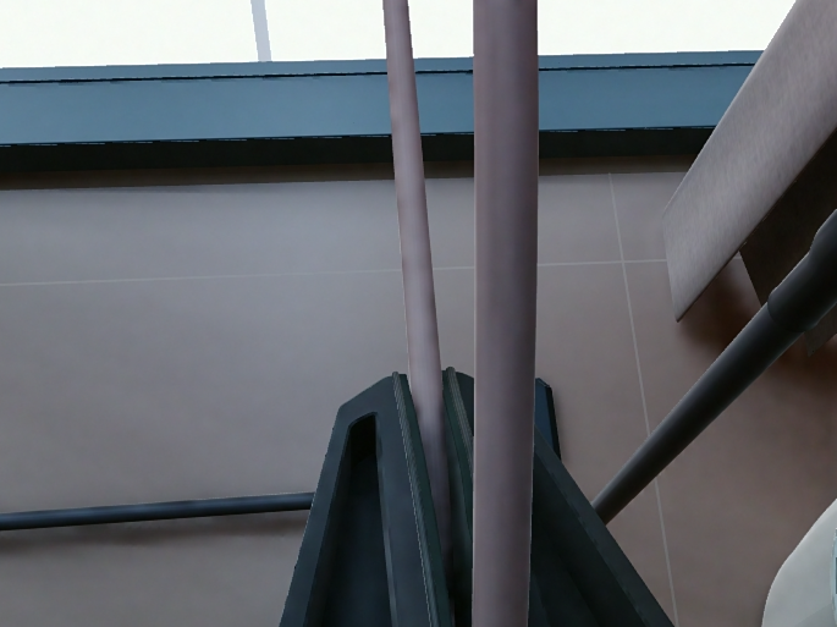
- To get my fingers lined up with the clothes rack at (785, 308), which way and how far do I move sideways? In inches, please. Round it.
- 7 inches to the right
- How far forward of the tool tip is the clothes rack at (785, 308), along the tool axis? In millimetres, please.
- 282 millimetres
